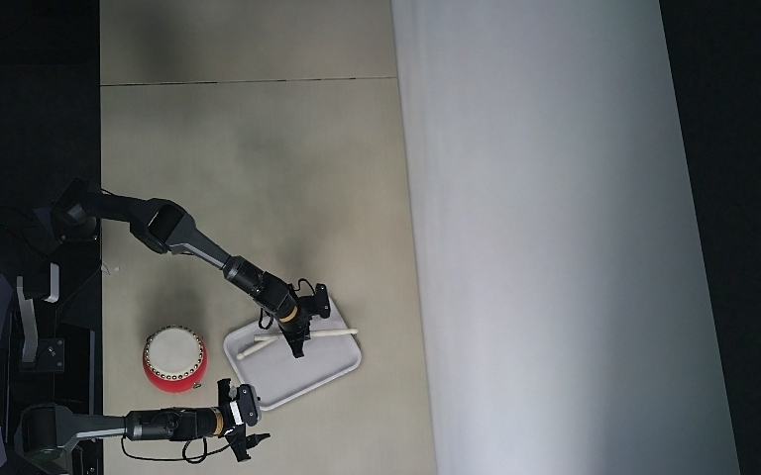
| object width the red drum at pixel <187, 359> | 0.4 feet |
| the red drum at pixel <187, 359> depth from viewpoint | 11.3 feet |
